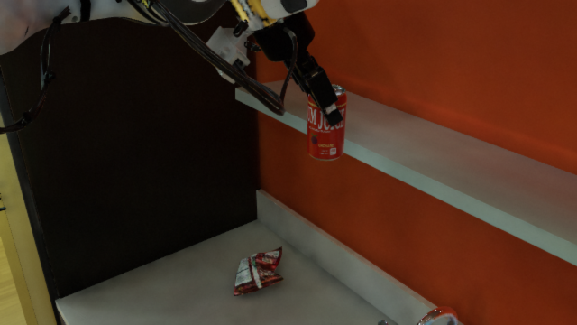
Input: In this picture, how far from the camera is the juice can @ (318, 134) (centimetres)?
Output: 77.2 centimetres from the camera.
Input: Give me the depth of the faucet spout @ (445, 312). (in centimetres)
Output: Its depth is about 90.4 centimetres.
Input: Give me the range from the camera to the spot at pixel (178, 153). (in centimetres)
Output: Approximately 136.2 centimetres.
